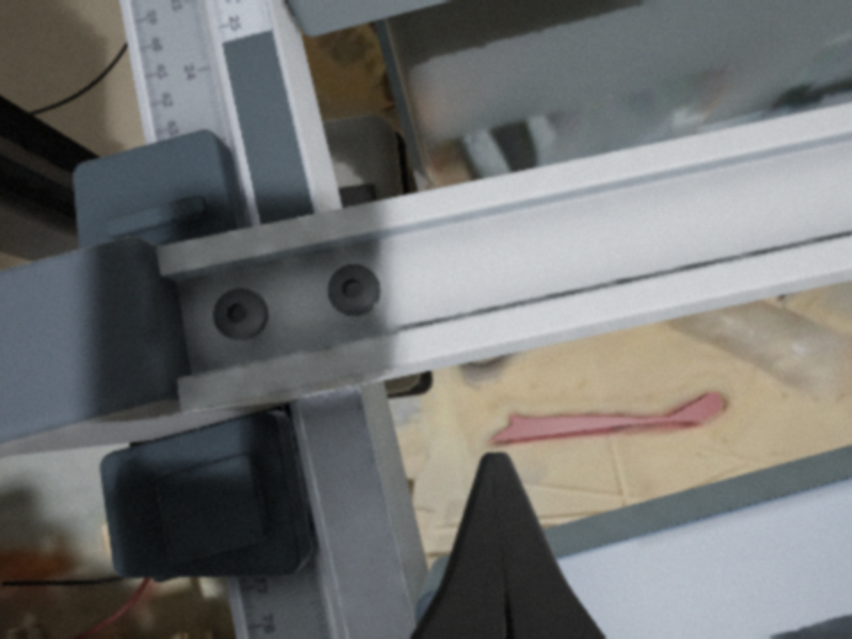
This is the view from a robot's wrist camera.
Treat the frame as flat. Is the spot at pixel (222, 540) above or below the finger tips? In the frame, the spot at pixel (222, 540) is below the finger tips.
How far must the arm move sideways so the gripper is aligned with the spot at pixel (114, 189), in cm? 10.9 cm to the left.
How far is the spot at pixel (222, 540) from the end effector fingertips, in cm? I estimate 8.4 cm.
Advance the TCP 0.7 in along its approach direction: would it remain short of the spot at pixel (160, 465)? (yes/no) Yes
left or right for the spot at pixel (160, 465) Confirmed: left.
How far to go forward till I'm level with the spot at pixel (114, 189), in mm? Still 85 mm.
